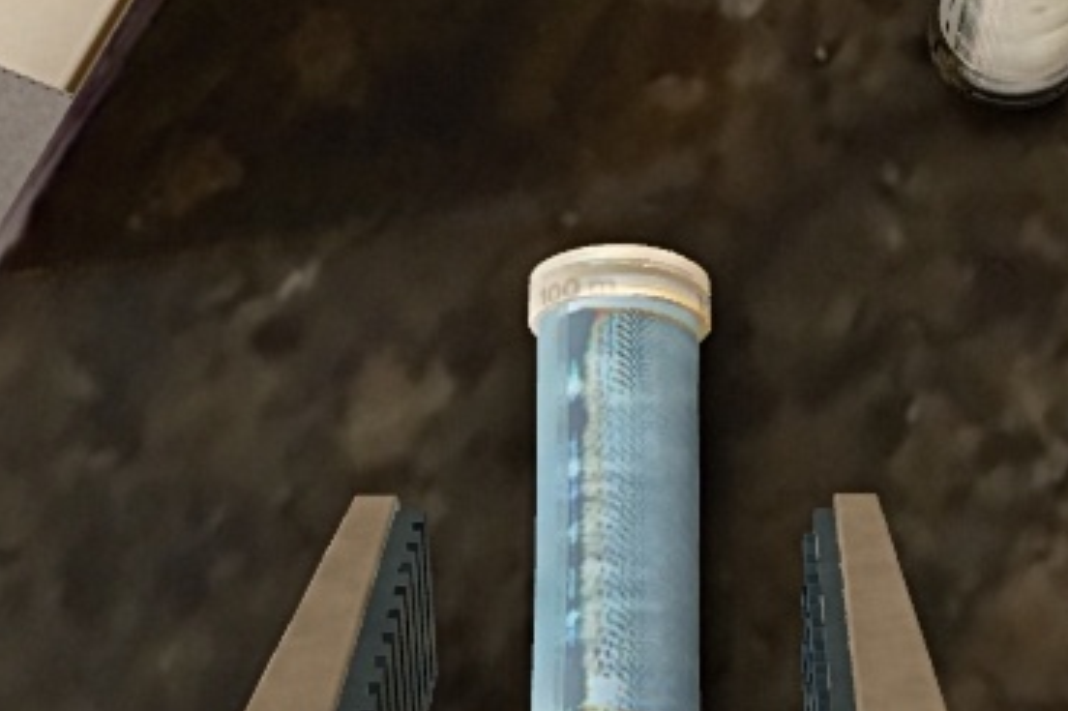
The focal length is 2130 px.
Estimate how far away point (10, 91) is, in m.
0.900
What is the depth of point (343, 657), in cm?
18.2
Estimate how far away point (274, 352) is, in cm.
25.0
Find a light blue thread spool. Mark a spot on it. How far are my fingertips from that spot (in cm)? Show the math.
Where the fingertips would meet: at (617, 590), depth ≈ 21.3 cm
Light blue thread spool: at (613, 578), depth ≈ 22.0 cm
Ahead = object depth - fingertip depth = 22.0 - 21.3 = 0.7 cm
Right of the fingertips ≈ -0.1 cm
Down from the fingertips ≈ -0.1 cm
Distance = √(ahead² + right² + down²) = √(0.7² + (-0.1)² + (-0.1)²) = 0.7 cm
